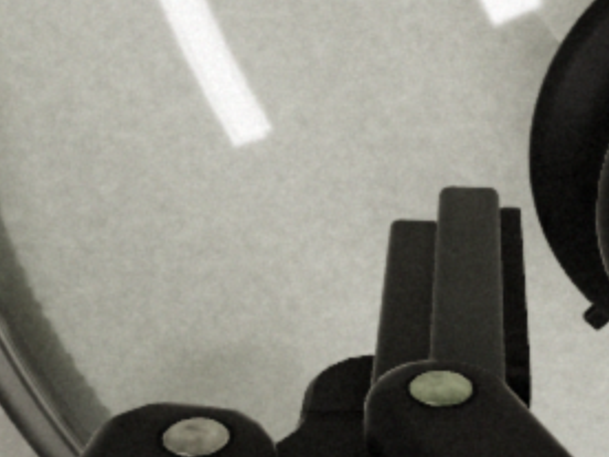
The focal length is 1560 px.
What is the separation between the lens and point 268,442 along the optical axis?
0.117 m

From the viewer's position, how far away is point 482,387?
12.1 cm

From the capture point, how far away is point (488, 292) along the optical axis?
140mm

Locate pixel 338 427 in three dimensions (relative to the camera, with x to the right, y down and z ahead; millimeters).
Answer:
(3, 16, 128)

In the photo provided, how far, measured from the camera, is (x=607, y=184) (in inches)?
6.78

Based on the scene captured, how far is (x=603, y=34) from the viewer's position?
0.181 metres

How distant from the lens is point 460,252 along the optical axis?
148 mm

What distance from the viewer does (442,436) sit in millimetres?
115

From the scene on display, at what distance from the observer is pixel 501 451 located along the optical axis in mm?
113

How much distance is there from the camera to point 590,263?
0.194 m

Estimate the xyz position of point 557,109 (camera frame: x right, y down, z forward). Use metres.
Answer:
(0.031, -0.014, 0.186)
